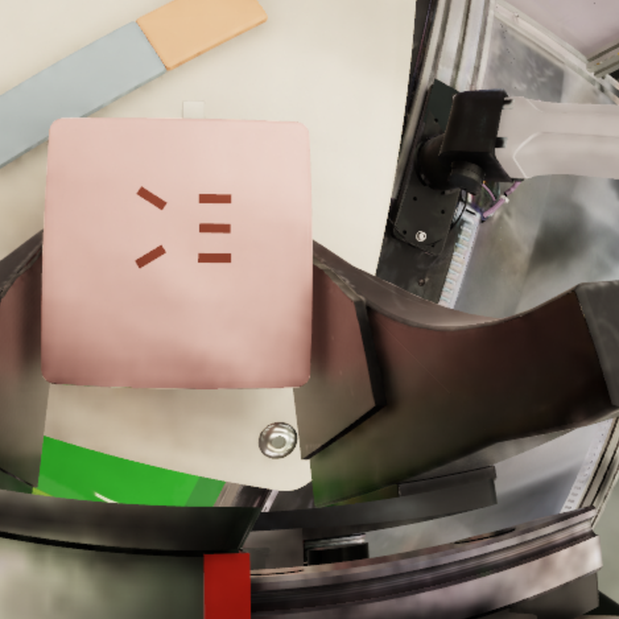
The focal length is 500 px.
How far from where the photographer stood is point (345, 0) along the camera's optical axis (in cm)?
17.8

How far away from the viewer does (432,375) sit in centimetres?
7.1

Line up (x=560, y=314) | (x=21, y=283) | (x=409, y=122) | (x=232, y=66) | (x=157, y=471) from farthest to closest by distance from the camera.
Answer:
(x=409, y=122) → (x=157, y=471) → (x=232, y=66) → (x=21, y=283) → (x=560, y=314)

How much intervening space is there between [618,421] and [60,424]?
32.83 inches

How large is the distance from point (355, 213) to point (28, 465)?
0.138 m

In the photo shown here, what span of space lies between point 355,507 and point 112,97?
14.8cm

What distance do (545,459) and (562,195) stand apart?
1.200 ft

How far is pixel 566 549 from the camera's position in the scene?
3.8cm

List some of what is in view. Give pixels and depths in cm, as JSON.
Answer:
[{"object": "pink cube", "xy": [140, 298], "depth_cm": 10.0}]

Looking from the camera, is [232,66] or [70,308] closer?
[70,308]

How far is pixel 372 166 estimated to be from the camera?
185 mm

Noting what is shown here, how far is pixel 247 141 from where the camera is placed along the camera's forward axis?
0.340 feet

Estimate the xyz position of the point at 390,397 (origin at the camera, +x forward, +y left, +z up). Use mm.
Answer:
(84, -14, -15)

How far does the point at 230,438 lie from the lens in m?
0.179

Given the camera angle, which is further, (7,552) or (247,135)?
(247,135)

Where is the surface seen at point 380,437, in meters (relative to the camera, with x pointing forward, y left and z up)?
(0.088, -0.013, -0.023)

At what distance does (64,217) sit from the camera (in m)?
0.094

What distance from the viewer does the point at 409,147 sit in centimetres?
56.7
